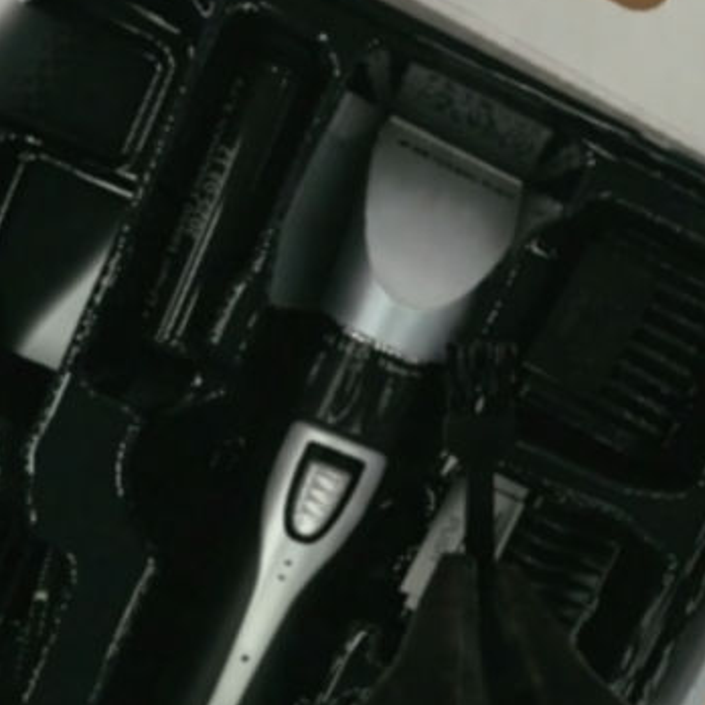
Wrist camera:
checking depth order, the point at (576, 689) or the point at (473, 154) nearer the camera?
A. the point at (473, 154)
B. the point at (576, 689)
B. the point at (576, 689)
checking depth order, the point at (669, 205) or the point at (138, 663) nearer the camera?
A. the point at (138, 663)
B. the point at (669, 205)
B. the point at (669, 205)
Estimate the true distance between the point at (473, 154) and the point at (481, 223).
18 mm.
How far is it from the point at (576, 689) over to the black cylindrical battery at (250, 140)?
A. 123 mm
B. 87 mm
A. 123 mm
